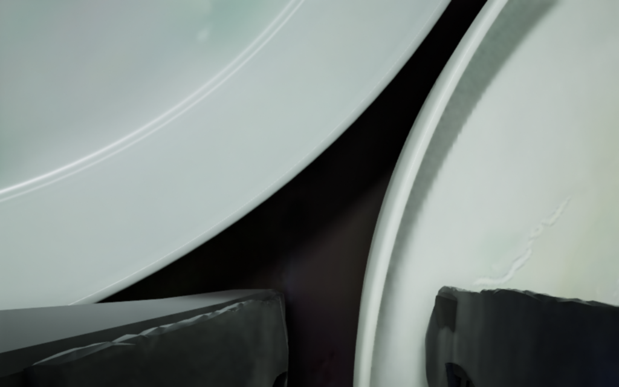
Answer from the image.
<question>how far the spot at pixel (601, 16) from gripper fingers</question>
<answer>It's 2.8 inches.</answer>
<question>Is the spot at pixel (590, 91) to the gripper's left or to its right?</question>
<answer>I'm going with right.</answer>
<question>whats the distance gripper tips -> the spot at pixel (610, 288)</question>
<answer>2.3 inches in a straight line.</answer>
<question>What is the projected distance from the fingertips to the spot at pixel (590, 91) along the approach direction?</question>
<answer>Roughly 0.9 inches.</answer>
